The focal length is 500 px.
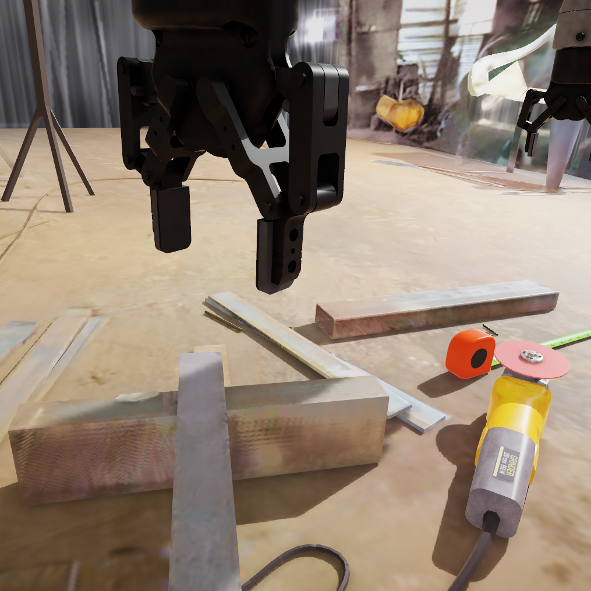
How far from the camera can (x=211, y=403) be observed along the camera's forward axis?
0.505m

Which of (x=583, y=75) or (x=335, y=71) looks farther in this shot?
(x=583, y=75)

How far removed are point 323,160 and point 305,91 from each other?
0.035 m

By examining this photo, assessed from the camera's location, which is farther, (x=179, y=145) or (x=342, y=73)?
(x=179, y=145)

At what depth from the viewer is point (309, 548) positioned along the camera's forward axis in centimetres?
46.1

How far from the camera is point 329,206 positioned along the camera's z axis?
222 mm

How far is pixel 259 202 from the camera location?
22.8 cm

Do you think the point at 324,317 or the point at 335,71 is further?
the point at 324,317

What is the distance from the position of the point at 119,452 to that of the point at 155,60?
0.381 metres

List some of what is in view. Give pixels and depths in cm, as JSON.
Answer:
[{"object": "rectangular metal bar", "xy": [502, 295], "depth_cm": 99.7}, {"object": "thick rectangular bar", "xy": [125, 445], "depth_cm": 49.3}, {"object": "long grey metal bar", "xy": [211, 496], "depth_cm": 40.1}, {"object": "dark grinder cord", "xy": [459, 580], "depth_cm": 42.5}, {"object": "flat bar", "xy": [257, 319], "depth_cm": 90.1}]

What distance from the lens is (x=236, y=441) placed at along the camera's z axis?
0.521 m

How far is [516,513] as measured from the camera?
0.468 meters

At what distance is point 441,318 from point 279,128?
30.17 inches

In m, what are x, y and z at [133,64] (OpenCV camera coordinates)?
(-0.086, -0.122, 0.265)

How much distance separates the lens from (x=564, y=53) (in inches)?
29.40

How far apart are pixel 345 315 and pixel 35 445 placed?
52.7 centimetres

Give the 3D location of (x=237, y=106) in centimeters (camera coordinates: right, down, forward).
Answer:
(-2.6, -8.4, 22.2)

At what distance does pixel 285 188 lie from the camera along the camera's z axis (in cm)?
24.2
